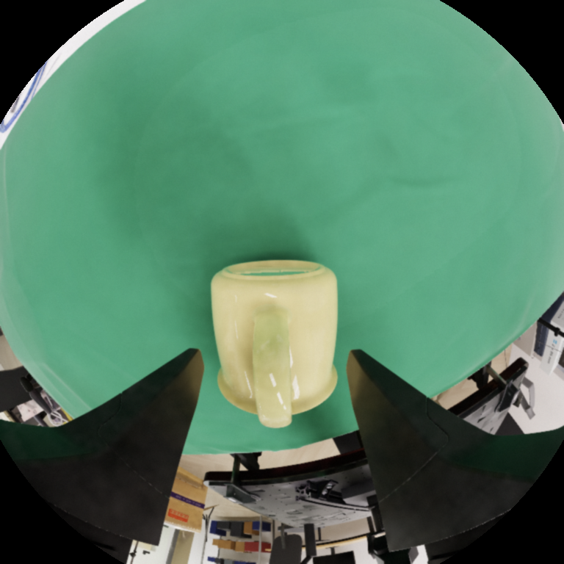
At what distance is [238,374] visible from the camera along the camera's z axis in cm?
12.7

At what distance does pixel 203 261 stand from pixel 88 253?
14.8 cm

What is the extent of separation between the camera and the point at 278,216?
0.589 feet

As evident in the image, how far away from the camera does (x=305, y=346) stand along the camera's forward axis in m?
0.119

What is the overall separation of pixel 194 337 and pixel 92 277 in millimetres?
144

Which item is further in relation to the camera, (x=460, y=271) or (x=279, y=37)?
(x=460, y=271)

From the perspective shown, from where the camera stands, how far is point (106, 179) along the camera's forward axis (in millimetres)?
159

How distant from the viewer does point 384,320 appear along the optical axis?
0.694 ft

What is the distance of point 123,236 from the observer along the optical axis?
0.586ft

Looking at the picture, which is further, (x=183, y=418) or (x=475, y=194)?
(x=475, y=194)

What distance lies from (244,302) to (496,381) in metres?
0.456

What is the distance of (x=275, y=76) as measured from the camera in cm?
13.8

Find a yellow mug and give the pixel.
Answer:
(264, 338)

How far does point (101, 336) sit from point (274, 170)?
0.283 meters

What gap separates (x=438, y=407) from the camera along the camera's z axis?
39mm

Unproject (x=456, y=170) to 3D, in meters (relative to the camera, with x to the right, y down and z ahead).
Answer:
(0.183, -0.117, 0.162)

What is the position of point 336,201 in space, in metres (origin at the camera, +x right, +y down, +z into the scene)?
(0.046, -0.068, 0.175)

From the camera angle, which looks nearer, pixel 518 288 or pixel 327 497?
pixel 518 288
